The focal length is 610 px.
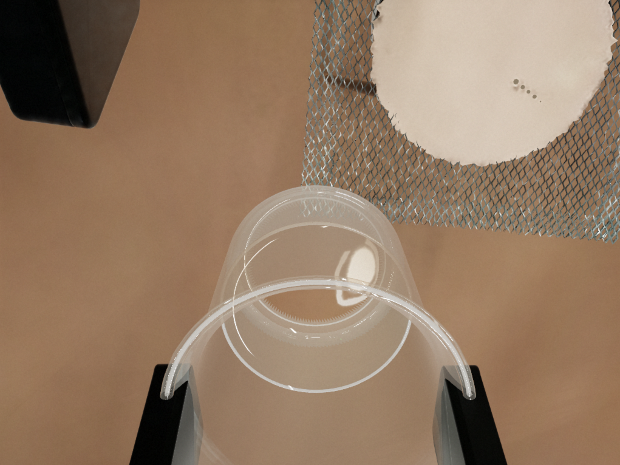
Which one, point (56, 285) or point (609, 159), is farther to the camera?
point (56, 285)

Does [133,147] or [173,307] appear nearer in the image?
[133,147]

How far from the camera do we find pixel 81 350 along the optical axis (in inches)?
16.34

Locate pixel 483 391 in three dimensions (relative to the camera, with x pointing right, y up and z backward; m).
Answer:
(0.033, -0.030, -0.114)

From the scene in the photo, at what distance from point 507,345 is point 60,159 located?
1.013 ft

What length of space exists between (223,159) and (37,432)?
0.25 metres

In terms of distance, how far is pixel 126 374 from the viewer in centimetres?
42.2

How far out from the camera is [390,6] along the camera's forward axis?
205 millimetres

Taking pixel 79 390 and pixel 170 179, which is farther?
pixel 79 390

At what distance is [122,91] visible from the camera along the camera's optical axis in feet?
1.13

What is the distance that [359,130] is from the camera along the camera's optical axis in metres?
0.35

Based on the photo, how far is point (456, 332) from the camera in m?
0.41

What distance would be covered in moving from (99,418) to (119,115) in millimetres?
224

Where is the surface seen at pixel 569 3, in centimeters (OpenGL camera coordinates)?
(8.7, 7.7, -20.4)

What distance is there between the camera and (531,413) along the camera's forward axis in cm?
43.1

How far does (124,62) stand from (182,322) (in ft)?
0.56

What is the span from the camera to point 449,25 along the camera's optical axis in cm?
20.7

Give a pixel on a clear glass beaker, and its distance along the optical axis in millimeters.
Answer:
[297,299], 155 millimeters
